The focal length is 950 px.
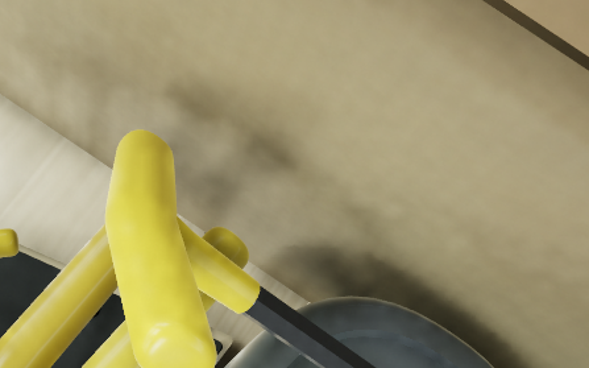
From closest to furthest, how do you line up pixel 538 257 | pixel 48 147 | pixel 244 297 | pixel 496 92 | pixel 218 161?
pixel 496 92 < pixel 244 297 < pixel 538 257 < pixel 218 161 < pixel 48 147

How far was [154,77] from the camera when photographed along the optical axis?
0.371 m

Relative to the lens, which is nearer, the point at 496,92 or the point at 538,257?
the point at 496,92

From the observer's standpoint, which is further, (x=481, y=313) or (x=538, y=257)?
(x=481, y=313)

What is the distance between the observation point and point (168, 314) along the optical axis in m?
0.219

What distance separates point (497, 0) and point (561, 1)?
14 millimetres

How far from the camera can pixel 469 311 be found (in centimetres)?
39.0

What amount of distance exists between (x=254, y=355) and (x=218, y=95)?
98mm

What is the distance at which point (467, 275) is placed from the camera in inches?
14.20

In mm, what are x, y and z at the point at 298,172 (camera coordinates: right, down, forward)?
(2, -5, 369)

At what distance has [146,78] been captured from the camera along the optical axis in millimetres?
377

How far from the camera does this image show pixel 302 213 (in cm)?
40.4

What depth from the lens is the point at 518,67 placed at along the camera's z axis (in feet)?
0.780

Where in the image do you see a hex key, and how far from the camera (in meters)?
[157,239], 0.248 meters

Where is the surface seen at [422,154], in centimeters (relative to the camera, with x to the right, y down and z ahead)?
(4.0, -0.9, 30.2)

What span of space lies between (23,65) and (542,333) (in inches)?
10.39

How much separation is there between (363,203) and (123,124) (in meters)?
0.136

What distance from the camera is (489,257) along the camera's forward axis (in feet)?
1.106
